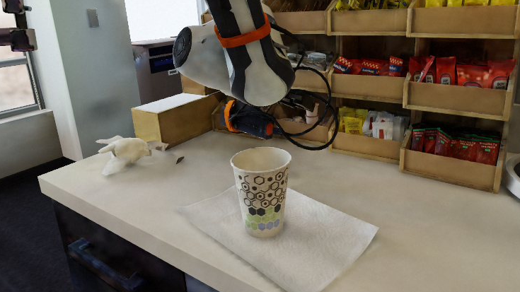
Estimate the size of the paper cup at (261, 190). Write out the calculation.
True span: about 13.5 cm
Edges: (261, 147), (261, 238)
Span in the image = 238 - 147 = 91 px
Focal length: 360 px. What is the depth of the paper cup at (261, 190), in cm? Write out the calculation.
Depth = focal length * true span / span in the image = 360 * 13.5 / 91 = 53.4 cm
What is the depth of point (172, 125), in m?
0.89
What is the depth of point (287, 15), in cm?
81.6
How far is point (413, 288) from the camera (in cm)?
43.1
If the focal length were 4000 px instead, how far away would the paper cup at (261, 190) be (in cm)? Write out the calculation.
Depth = focal length * true span / span in the image = 4000 * 13.5 / 91 = 593.4 cm
